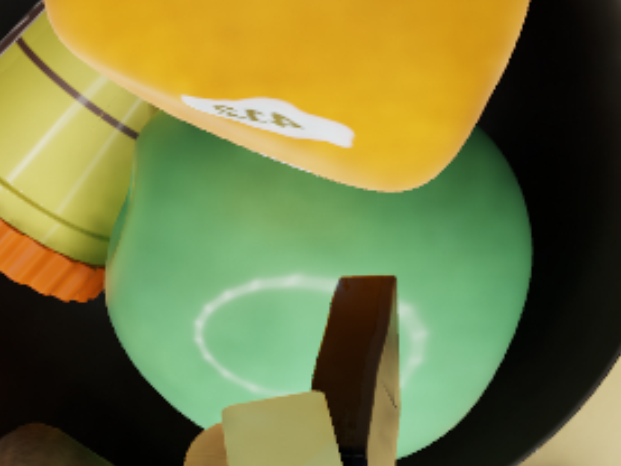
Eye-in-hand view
Is pixel x=124, y=92 nearer the camera than pixel x=388, y=32 is?
No
Depth of pixel x=158, y=222 from the viewer? Tell me briefly.
About 25.8 centimetres.
What depth would a depth sensor at the camera report for pixel x=350, y=218? Tell me briefly.
It's roughly 25.2 centimetres from the lens.
Could you work out the distance between pixel x=158, y=222 and pixel x=196, y=272? Tell me briefly.
approx 1.2 centimetres
